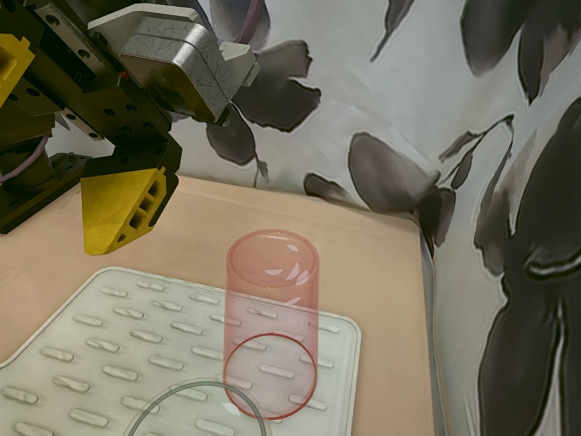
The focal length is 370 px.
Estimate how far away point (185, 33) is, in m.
0.16
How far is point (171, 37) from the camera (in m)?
0.16
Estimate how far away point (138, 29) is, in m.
0.17
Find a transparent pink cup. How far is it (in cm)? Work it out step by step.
Location: (283, 261)
Opposite edges: (224, 323), (318, 325)
Apparent span = √((318 - 224)² + (325 - 323)²) = 94 px
True span ≈ 7.0 cm
Distance from the camera = focal length × true span / apparent span = 370 × 7.0 / 94 = 27.6 cm
